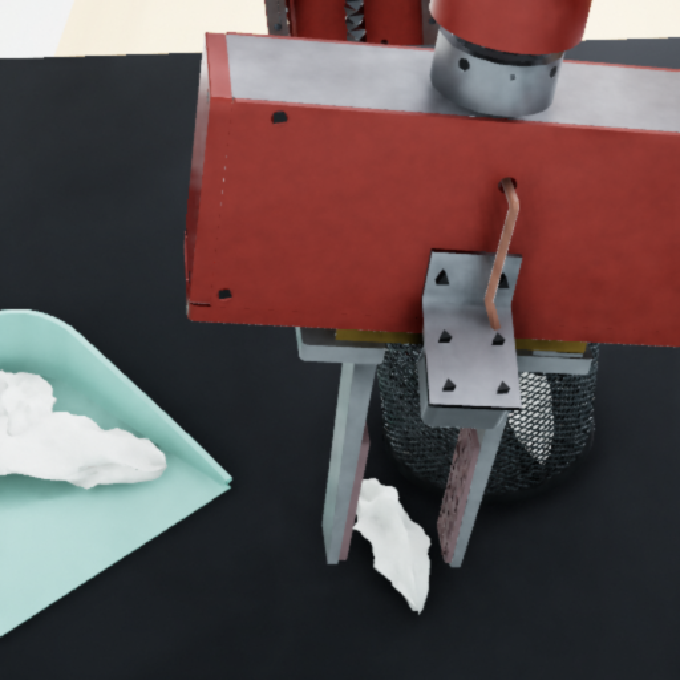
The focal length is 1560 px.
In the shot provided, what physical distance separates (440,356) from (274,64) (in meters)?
0.10

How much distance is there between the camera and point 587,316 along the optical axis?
47.2 cm

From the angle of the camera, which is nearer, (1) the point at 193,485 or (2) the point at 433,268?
(2) the point at 433,268

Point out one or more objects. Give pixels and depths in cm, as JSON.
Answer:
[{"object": "white crumpled tissue", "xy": [84, 444], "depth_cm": 60.9}]

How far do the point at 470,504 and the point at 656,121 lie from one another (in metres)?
0.15

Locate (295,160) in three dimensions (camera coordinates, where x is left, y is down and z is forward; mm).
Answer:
(12, -49, 429)

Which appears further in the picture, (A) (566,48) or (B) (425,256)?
(B) (425,256)

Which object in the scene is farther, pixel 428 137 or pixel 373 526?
pixel 373 526

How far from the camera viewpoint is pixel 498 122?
0.43 meters

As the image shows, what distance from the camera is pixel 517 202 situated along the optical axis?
43.3 cm

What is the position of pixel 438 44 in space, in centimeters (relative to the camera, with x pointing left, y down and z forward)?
(-2.8, -8.2, 43.5)

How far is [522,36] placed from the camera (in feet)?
1.36

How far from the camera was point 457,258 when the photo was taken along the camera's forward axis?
45.2cm

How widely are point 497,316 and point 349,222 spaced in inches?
2.08

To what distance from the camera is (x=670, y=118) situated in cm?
44.5

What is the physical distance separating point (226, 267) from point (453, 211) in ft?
0.22

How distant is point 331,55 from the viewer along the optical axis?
0.45 meters

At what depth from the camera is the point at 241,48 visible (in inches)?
17.42
